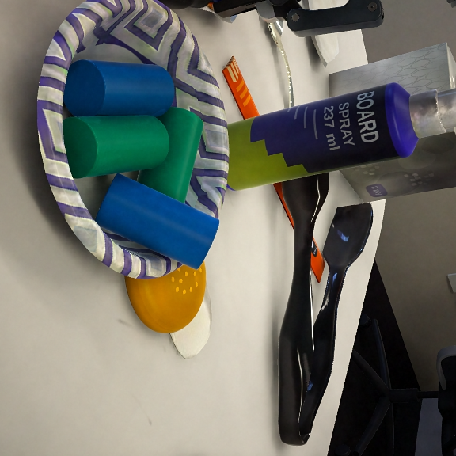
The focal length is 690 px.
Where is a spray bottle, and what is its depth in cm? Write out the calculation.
Pixel: (363, 126)
Edges: (310, 102), (324, 172)
Apparent span = √((324 - 310)² + (172 - 102)²) = 71 px
Physical span ≈ 5.0 cm
Distance from the camera = focal length · physical span / apparent span = 690 · 5.0 / 71 = 48.6 cm
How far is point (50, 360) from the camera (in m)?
0.331
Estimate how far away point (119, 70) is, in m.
0.351
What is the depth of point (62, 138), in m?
0.307
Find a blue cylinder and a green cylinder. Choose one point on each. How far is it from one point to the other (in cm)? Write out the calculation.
Blue cylinder: pixel (157, 228), depth ≈ 34.8 cm
Green cylinder: pixel (143, 143), depth ≈ 35.2 cm
Offset across the image ≈ 4.4 cm
Depth offset = 35.2 - 34.8 = 0.4 cm
Total distance = √(offset across the image² + depth offset²) = √(4.4² + 0.4²) = 4.4 cm
